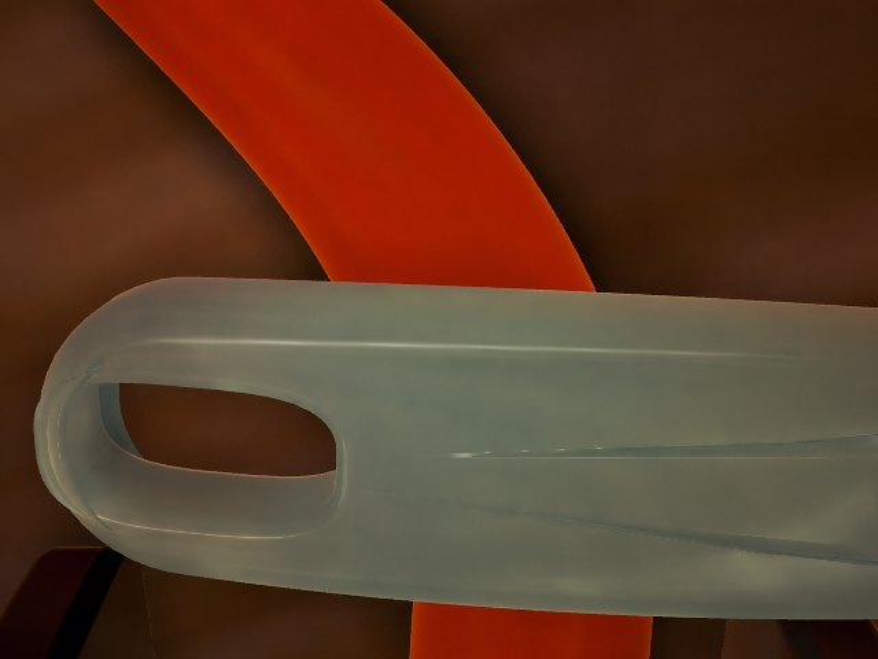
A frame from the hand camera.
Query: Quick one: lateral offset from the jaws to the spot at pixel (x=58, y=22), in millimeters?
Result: Maybe 28 mm to the left.
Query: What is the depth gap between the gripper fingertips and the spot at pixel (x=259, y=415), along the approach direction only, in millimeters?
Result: About 9 mm, forward only.
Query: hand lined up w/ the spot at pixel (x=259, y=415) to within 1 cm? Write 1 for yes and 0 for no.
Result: 0
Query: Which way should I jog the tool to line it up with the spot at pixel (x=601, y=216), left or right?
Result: The spot at pixel (x=601, y=216)? right.
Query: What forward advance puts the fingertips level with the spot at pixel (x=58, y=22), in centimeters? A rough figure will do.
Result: Approximately 1 cm.
